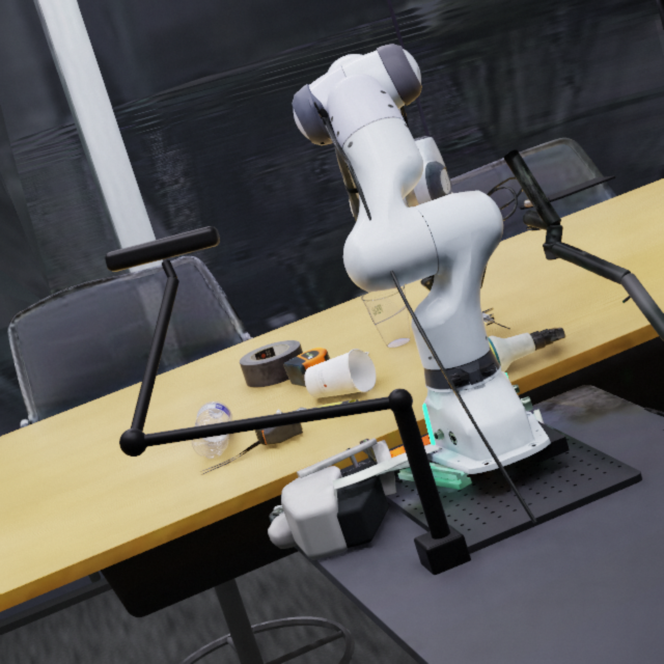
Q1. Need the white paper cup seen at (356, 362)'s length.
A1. Around 0.4 ft, longest side.

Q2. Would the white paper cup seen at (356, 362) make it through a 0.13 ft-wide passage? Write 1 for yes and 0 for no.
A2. 0

